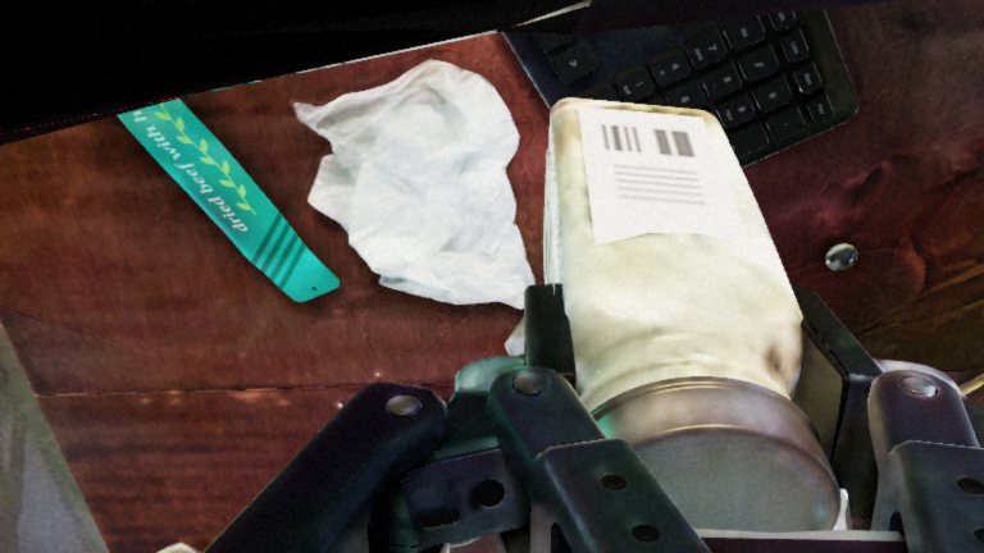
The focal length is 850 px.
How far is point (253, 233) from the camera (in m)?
0.482
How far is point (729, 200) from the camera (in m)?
0.177
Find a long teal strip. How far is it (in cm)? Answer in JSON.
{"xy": [214, 191], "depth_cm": 46.4}
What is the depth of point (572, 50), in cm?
41.6
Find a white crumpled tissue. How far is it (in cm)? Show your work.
Location: (454, 126)
Edge pixels: (313, 208), (508, 179)
Span in pixels = √((508 − 313)² + (208 − 179)²) = 197 px
Real span ≈ 11.0 cm
Distance from the camera = focal length × real span / span in pixels = 850 × 11.0 / 197 = 47.5 cm
